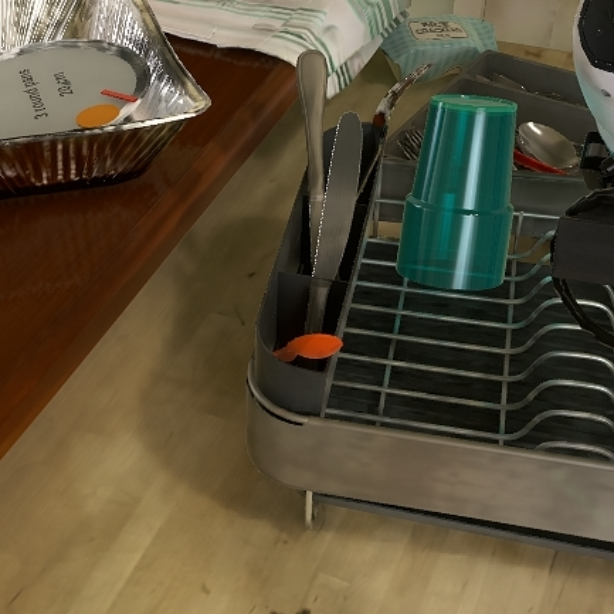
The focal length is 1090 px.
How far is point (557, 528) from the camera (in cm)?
68.0
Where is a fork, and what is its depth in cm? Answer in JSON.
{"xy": [379, 121], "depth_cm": 86.8}
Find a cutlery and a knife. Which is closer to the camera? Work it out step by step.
Cutlery: pixel (552, 151), depth ≈ 107.7 cm
Knife: pixel (348, 192), depth ≈ 74.8 cm
Compare the depths: 74.8 < 107.7
Closer to the camera: knife
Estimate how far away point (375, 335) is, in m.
0.843
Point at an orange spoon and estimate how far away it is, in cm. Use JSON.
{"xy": [299, 345], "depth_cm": 64.8}
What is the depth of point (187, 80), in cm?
81.4
